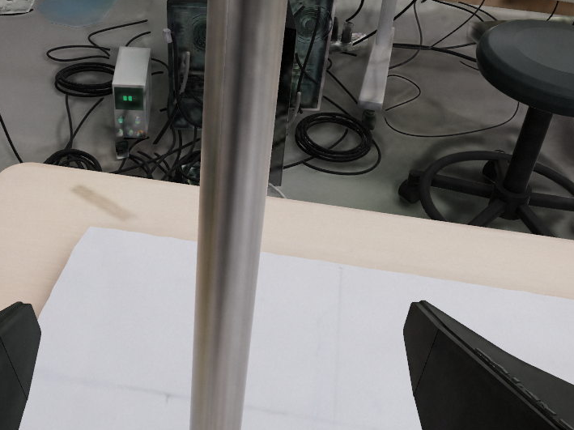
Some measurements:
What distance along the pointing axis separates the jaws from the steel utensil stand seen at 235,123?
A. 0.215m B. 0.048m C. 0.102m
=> B
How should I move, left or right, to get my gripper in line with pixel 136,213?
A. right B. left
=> B
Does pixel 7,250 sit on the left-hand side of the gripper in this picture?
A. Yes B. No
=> A
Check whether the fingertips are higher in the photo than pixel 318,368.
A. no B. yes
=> B
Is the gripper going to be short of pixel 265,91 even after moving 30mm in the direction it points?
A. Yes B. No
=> A
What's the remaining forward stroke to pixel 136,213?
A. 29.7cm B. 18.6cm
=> A
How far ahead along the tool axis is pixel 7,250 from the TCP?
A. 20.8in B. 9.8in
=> B
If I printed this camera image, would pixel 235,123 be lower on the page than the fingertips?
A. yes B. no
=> B
